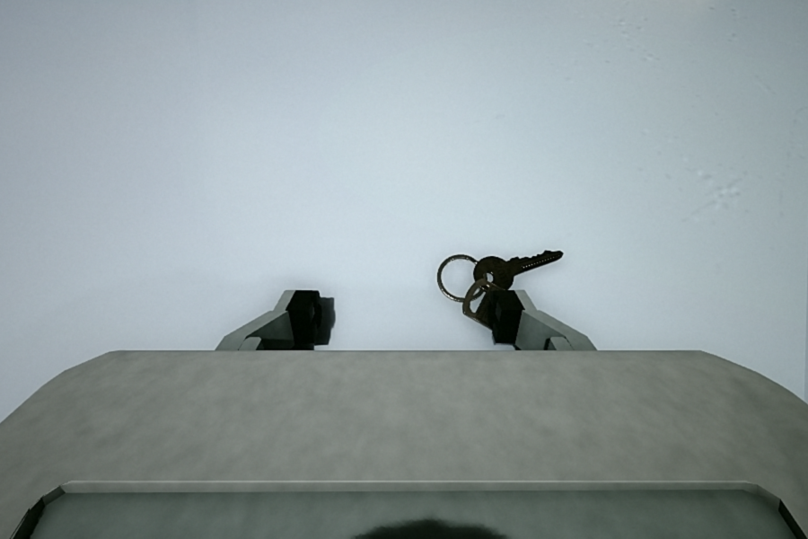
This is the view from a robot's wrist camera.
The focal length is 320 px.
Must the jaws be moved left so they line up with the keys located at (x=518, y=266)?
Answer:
no
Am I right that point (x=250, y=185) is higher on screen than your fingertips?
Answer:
yes
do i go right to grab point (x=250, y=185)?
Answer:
no
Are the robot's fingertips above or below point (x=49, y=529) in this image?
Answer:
above
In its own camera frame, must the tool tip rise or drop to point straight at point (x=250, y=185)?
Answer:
up
